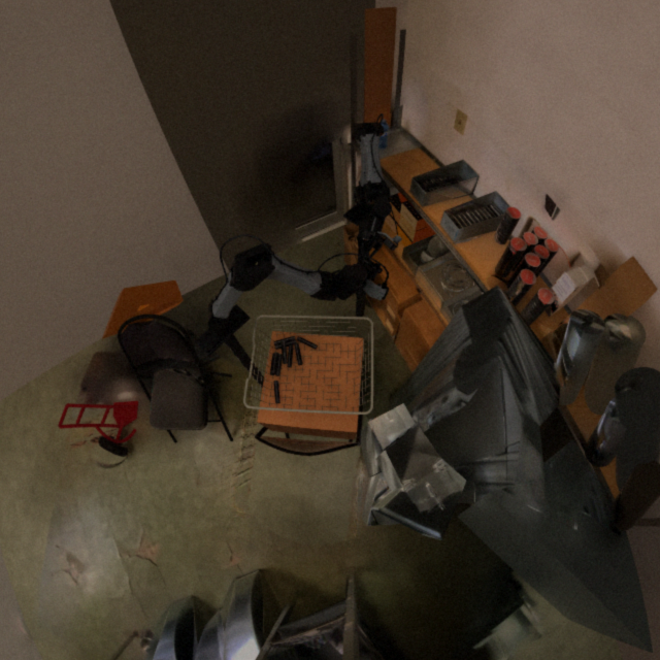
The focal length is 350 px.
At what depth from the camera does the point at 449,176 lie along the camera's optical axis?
1485 millimetres

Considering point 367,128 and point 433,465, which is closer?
point 367,128

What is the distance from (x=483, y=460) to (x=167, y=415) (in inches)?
62.90

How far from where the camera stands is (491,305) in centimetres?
112.9

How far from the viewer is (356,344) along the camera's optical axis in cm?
153.9

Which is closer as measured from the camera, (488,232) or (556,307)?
(556,307)

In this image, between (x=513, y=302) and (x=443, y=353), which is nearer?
(x=513, y=302)

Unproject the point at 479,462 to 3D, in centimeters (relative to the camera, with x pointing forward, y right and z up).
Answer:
(125.2, 60.3, -53.5)

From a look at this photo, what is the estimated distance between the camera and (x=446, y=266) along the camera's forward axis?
73.21 inches

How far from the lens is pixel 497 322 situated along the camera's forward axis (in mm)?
1102

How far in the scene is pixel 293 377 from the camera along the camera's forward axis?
1.487m

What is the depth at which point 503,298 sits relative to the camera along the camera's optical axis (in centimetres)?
113.9

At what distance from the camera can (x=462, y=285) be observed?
1.823 m

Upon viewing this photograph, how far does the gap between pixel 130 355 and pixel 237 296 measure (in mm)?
1015

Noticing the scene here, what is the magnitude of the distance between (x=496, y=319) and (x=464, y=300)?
26.27 inches

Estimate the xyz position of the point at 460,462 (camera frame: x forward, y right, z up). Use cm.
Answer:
(141.5, 58.7, -59.5)

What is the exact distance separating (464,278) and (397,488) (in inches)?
44.34
